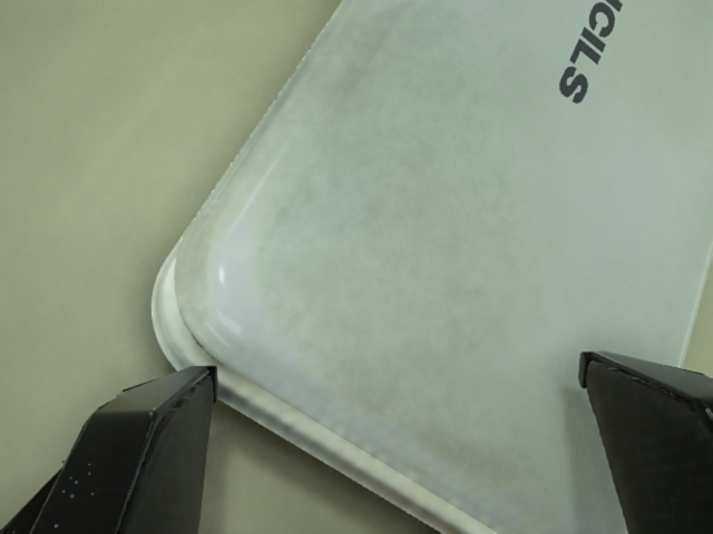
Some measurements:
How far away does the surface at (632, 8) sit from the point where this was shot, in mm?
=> 147 mm.
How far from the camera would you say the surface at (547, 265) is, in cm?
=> 12.0 cm.
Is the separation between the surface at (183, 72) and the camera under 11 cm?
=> No.
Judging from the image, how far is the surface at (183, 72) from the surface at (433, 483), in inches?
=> 3.5 in.
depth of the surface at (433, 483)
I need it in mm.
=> 105 mm.
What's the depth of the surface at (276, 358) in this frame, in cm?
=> 9.8 cm.
